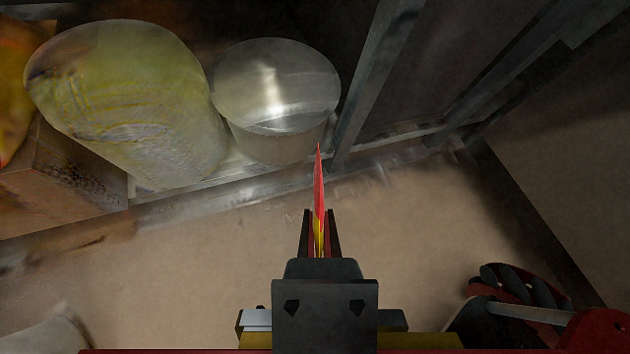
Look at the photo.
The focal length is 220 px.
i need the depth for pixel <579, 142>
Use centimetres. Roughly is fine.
roughly 41cm
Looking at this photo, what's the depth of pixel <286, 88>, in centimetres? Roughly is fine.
roughly 39cm
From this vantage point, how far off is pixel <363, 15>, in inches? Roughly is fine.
roughly 16in
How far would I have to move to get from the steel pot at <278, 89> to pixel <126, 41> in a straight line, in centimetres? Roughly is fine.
roughly 21cm
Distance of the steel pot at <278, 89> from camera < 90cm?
yes
